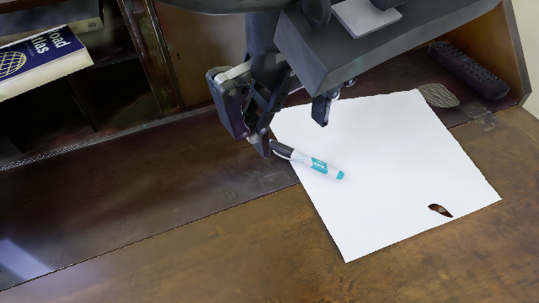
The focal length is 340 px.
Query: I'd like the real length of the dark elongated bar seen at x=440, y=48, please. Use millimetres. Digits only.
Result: 179
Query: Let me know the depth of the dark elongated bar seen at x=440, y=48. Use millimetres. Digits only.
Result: 702
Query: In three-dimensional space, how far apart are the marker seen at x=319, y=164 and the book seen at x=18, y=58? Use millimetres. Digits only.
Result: 462
